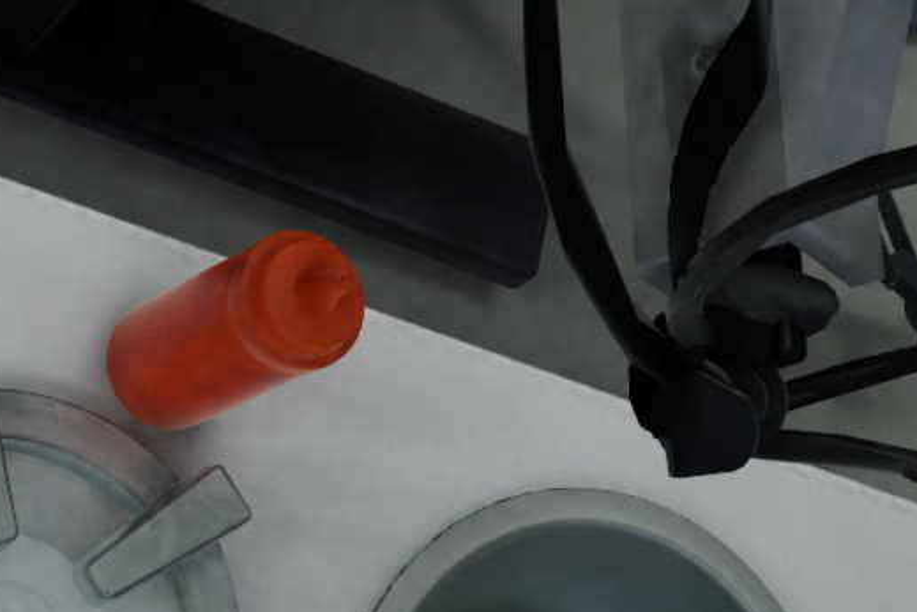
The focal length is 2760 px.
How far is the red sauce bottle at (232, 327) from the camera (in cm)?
70.0
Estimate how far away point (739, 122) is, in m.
0.441
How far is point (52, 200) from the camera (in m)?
0.750
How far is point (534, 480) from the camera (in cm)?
79.6
